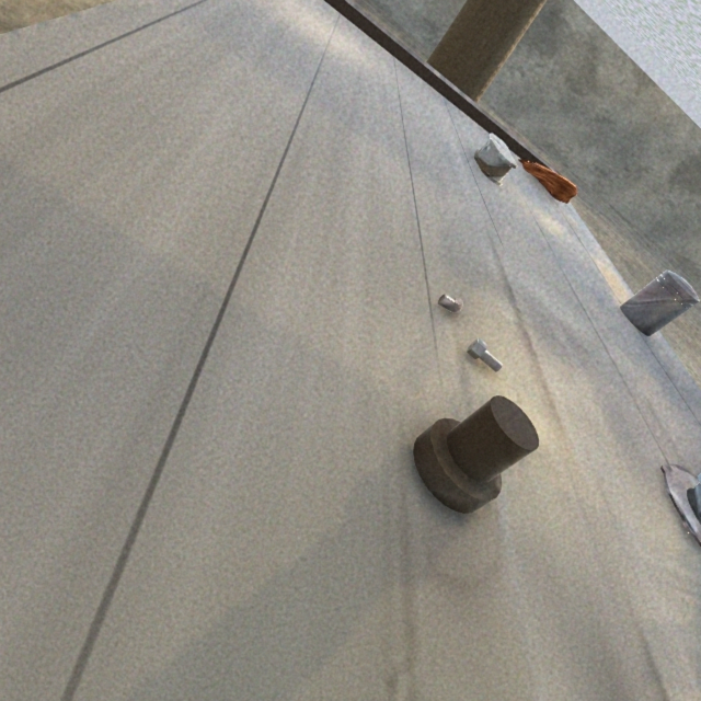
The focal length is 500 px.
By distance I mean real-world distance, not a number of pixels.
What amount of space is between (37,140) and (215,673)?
20.9 cm

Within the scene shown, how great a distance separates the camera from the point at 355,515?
0.576 ft

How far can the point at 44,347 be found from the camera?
0.148m

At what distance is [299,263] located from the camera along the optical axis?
263 mm

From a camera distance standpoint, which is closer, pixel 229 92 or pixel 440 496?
pixel 440 496

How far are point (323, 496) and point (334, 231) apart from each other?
0.611 feet

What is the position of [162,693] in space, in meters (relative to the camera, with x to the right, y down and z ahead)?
(-0.042, 0.076, 0.111)

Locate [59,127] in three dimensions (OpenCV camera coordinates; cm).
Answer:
(-12.8, -9.8, 22.0)

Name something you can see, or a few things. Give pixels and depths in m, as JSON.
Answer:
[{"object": "dark stub", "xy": [458, 464], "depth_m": 0.203}, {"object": "orange-brown scrap", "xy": [554, 187], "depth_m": 0.911}, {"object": "clutch plate", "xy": [678, 485], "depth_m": 0.361}, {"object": "small steel bolt", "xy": [478, 349], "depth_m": 0.301}, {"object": "grey piston", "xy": [650, 301], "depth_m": 0.619}]

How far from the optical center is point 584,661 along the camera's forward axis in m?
0.195

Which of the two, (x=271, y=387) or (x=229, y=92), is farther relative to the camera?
(x=229, y=92)

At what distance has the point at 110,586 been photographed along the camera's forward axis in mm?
119

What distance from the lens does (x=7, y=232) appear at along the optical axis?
0.167 meters

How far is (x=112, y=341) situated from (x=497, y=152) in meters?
0.655

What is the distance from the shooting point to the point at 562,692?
0.178 meters

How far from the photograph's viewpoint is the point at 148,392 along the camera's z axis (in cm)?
15.9

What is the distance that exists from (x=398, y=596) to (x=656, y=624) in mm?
159

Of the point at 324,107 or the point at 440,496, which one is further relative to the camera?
the point at 324,107
